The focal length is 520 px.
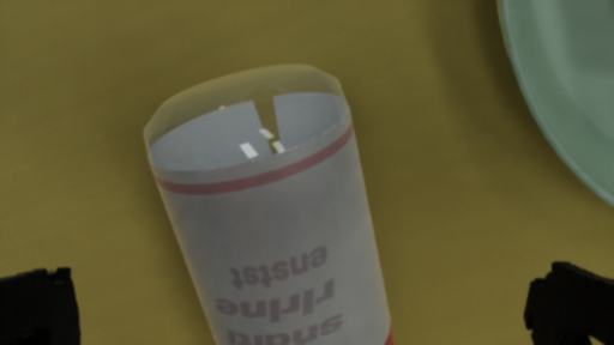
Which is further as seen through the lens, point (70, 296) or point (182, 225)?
point (182, 225)

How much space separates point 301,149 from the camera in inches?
5.02

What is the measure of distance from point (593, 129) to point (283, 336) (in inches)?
4.73

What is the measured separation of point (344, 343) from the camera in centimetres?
15.1

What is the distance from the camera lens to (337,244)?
14.1cm

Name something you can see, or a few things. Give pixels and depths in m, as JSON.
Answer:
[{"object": "bottle", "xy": [286, 255], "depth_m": 0.135}]

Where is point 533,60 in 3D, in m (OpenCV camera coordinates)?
(0.070, -0.035, 0.160)

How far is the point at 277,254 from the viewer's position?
13.5 cm

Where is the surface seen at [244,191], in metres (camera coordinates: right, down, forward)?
(-0.015, 0.005, 0.127)

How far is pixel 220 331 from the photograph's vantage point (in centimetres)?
15.5

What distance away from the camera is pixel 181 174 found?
0.425ft

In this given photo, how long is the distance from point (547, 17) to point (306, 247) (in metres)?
0.102

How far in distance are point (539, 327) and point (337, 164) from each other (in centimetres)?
6.3

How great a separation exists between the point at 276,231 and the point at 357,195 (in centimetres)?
2.8

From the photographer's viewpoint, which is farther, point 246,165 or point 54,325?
point 246,165

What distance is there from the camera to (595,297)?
7.5cm

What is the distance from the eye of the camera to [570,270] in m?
0.082

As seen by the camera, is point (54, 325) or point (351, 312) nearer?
point (54, 325)
